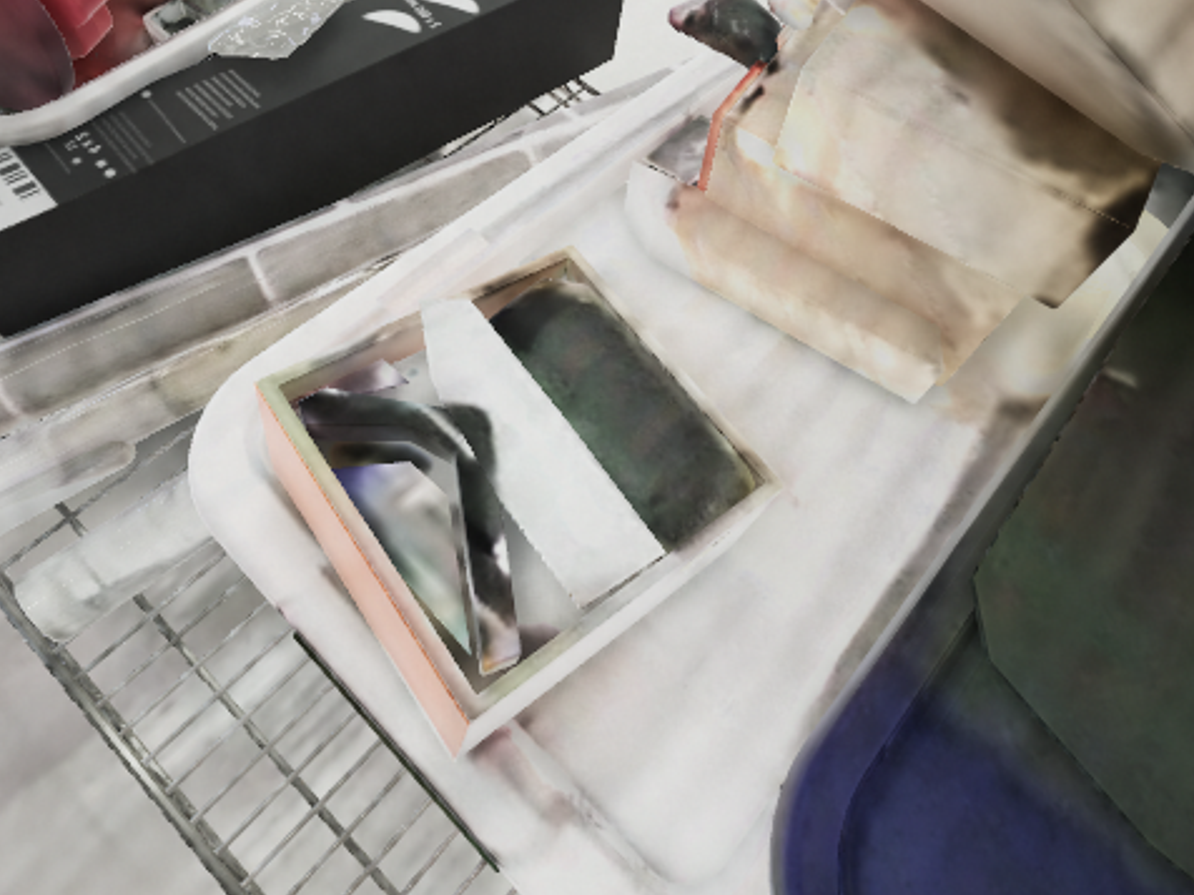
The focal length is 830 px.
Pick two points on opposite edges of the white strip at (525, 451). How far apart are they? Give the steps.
Physical size ≈ 12.1 cm
Opposite edges: (419, 309), (623, 581)
Size in pixels = √((623 - 419)² + (581 - 309)²) = 340 px
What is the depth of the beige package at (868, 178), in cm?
35.5
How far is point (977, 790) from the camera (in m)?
0.231
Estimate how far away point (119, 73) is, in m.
0.478
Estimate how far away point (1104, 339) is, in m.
0.312
